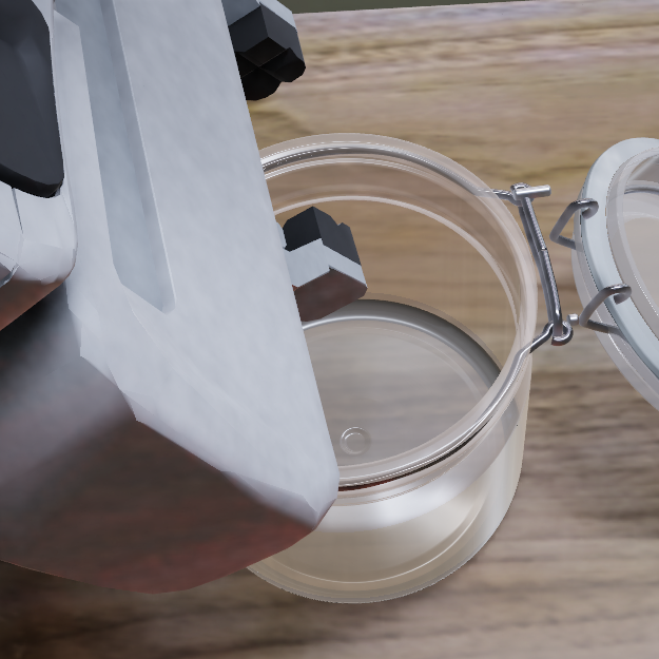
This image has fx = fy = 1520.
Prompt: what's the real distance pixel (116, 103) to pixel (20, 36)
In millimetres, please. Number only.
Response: 51

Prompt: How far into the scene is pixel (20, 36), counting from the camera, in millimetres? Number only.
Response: 194

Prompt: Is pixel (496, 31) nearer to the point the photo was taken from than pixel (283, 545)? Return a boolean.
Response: false

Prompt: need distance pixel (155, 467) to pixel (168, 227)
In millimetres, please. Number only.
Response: 43

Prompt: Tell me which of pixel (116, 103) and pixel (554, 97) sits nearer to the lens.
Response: pixel (116, 103)

